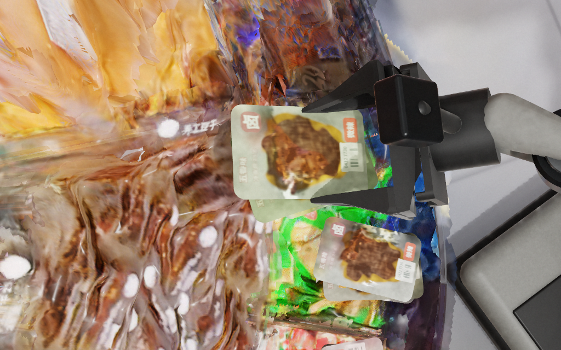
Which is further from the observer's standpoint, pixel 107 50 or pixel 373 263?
pixel 373 263

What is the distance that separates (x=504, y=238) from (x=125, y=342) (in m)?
1.22

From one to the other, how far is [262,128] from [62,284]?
0.19 m

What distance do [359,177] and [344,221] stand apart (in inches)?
9.28

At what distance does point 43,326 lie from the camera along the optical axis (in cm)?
52.9

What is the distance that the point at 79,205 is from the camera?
0.55 meters

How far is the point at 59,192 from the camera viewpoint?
547 millimetres

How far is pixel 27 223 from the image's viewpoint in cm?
53.2

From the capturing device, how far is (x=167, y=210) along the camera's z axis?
558 millimetres

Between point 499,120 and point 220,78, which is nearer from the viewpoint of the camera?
point 499,120

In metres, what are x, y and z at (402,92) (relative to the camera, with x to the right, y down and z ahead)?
(0.076, -0.052, 0.439)

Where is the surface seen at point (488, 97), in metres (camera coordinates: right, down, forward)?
(0.151, -0.057, 0.514)

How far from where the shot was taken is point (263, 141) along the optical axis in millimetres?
559

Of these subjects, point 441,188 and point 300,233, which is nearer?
point 441,188

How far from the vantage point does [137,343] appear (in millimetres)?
537

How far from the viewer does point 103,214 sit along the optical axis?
0.56 metres

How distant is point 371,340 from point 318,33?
1.169ft
